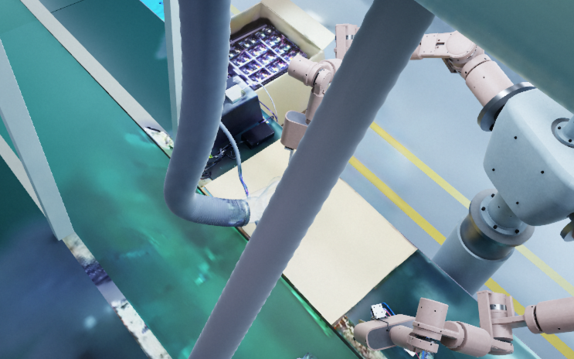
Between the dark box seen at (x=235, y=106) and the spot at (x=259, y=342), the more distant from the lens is the dark box seen at (x=235, y=106).
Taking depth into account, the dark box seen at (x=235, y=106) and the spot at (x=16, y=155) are 71 cm apart.
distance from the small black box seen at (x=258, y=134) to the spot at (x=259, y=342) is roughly 70 cm
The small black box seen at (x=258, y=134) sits 189 cm from the camera.
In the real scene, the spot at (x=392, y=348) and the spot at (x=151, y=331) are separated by 66 cm, point to point.
